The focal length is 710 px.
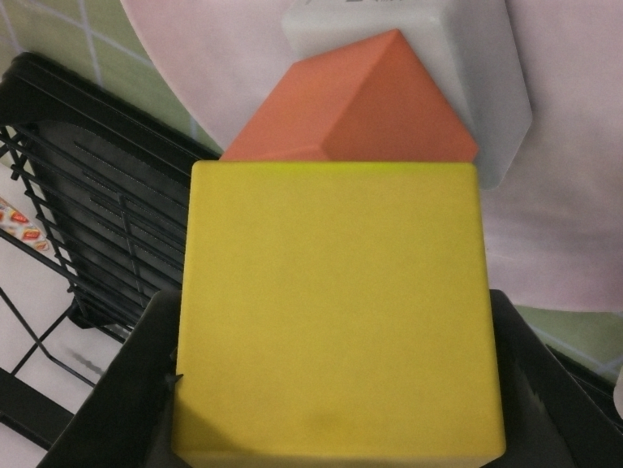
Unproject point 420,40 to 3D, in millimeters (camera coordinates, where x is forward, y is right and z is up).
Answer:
(145, 22, 40)

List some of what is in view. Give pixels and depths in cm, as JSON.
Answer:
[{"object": "black dish rack", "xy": [98, 186], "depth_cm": 36.9}]

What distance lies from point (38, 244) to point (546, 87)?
0.43 metres

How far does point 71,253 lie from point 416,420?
36.9cm

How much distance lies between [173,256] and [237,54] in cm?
19.1

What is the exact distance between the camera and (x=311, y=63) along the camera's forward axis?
163 millimetres

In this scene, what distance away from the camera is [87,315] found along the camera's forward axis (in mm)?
550

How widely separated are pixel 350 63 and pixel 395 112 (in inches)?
0.57

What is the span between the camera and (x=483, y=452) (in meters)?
0.07

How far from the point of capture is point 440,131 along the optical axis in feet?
0.50

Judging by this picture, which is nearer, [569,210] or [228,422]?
[228,422]

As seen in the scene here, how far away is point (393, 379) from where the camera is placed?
7.4 cm

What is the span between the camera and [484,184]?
17.2 cm

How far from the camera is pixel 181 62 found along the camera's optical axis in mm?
228

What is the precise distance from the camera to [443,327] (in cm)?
7.6

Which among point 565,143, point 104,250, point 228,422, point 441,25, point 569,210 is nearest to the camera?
point 228,422

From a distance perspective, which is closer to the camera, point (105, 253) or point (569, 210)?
point (569, 210)

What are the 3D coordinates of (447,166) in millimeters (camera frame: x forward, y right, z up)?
(84, 16, 8)
